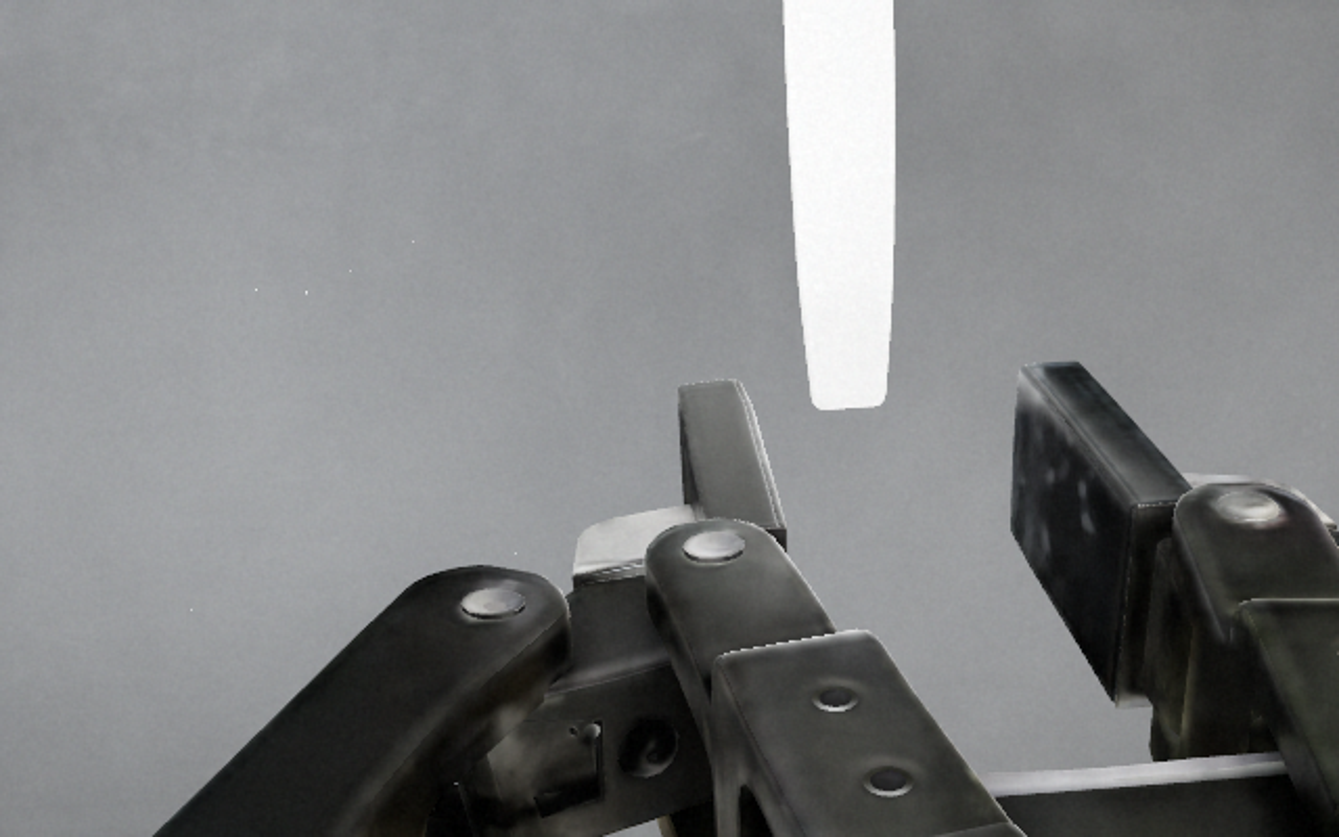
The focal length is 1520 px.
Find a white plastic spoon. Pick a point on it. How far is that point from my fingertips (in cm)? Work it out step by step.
Where the fingertips would meet: at (874, 457), depth ≈ 17.3 cm
White plastic spoon: at (837, 99), depth ≈ 18.5 cm
Forward = object depth − fingertip depth = 18.5 − 17.3 = 1.2 cm
Right of the fingertips ≈ -0.3 cm
Down from the fingertips ≈ -4.3 cm
Distance = √(forward² + right² + down²) = √(1.2² + (-0.3)² + (-4.3)²) = 4.5 cm
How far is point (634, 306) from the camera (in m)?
0.319
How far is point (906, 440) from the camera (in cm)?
33.0
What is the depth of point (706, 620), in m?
0.115
